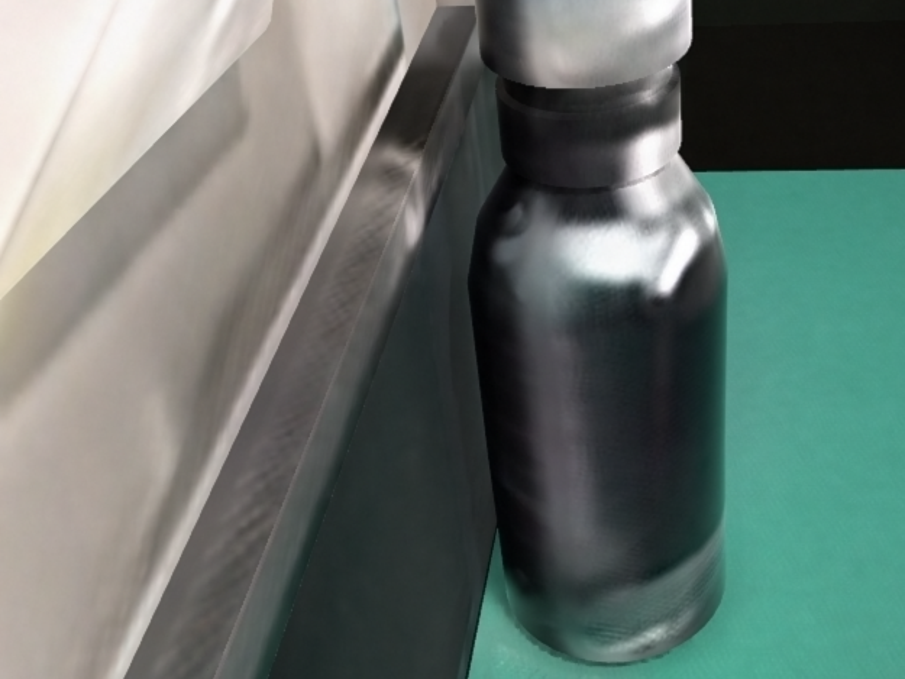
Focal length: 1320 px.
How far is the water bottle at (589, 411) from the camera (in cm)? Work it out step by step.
Actual size ≈ 7.0 cm
Endpoints: (483, 419), (725, 401)
Apparent size = √((725 - 483)² + (419 - 401)²) = 243 px
Depth = focal length · actual size / apparent size = 1320 · 7.0 / 243 = 38.0 cm
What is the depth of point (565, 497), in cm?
37.8
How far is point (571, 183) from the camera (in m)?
0.33
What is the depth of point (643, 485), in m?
0.37
